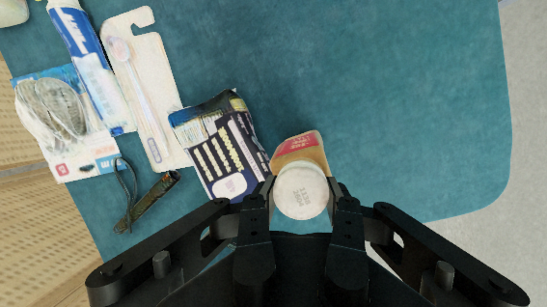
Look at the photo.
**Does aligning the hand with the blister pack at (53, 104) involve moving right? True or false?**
false

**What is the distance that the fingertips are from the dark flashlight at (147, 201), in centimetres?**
approximately 27.7 centimetres

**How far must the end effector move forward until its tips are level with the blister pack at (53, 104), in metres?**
approximately 0.107 metres

